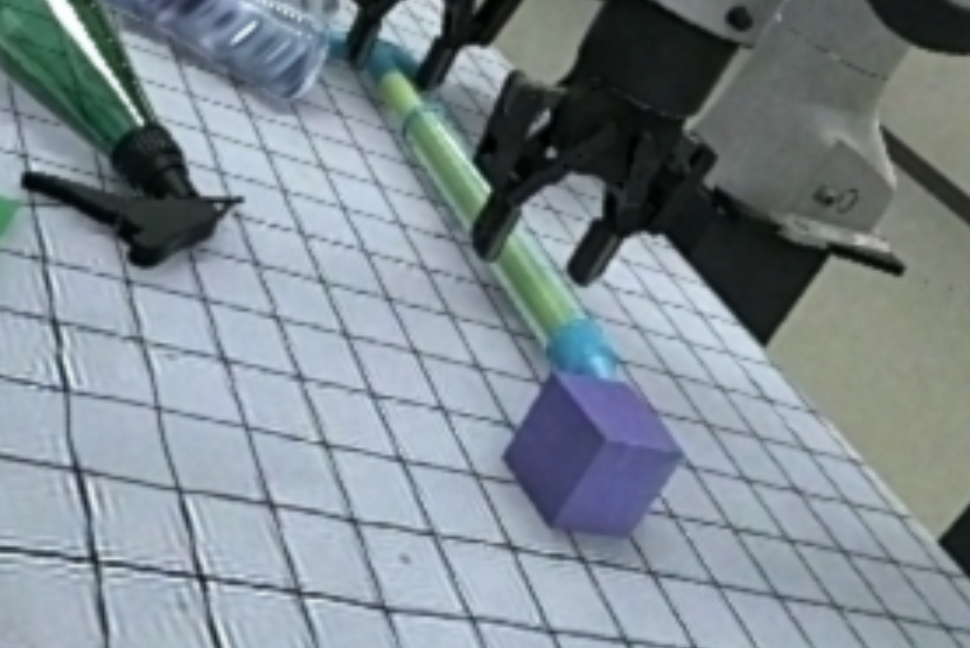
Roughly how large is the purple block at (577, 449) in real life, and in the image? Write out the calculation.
True size ~ 7.0 cm
Edge pixels: (525, 414), (654, 500)
Apparent size = sqrt((654 - 525)**2 + (500 - 414)**2) = 155 px
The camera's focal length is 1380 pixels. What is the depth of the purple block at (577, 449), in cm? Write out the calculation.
Depth = focal length * true size / apparent size = 1380 * 7.0 / 155 = 62.3 cm
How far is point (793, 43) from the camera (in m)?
1.135
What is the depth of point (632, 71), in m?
0.711
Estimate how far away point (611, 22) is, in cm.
71.5
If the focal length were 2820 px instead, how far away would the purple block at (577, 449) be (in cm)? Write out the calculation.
Depth = focal length * true size / apparent size = 2820 * 7.0 / 155 = 127.4 cm
